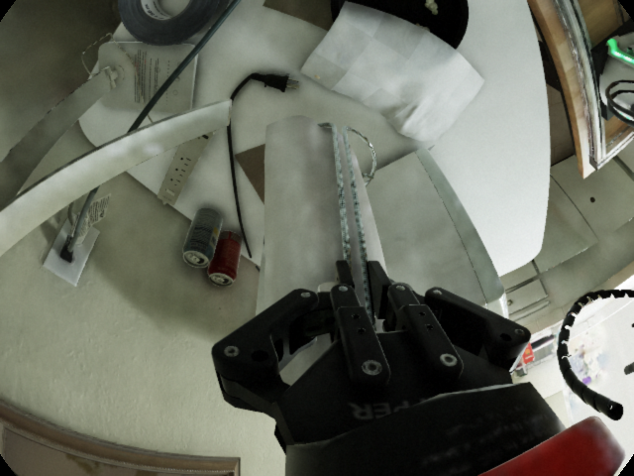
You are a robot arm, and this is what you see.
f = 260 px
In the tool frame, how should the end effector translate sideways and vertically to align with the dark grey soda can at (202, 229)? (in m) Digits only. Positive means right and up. [-0.241, -0.056]
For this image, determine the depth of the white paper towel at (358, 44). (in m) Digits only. 0.256
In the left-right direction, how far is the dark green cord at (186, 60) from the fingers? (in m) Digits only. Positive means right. -0.176
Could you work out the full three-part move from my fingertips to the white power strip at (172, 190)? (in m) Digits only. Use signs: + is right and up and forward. [-0.296, 0.025, 0.315]
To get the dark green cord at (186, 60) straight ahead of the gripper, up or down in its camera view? up
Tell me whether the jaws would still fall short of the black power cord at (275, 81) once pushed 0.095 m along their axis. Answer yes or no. yes
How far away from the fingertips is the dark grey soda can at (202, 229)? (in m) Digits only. 0.405
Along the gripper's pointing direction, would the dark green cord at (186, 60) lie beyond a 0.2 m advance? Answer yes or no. no
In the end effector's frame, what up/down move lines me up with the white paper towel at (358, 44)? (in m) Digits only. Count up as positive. 0.220
